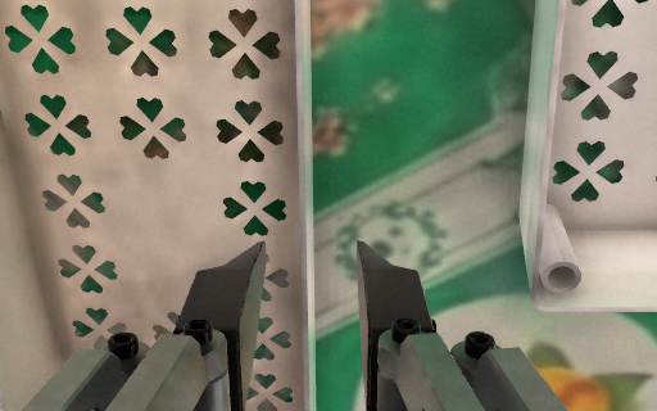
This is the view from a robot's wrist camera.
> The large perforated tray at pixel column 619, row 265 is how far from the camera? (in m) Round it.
0.21
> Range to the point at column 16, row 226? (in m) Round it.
0.23
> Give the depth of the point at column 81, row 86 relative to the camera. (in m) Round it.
0.21
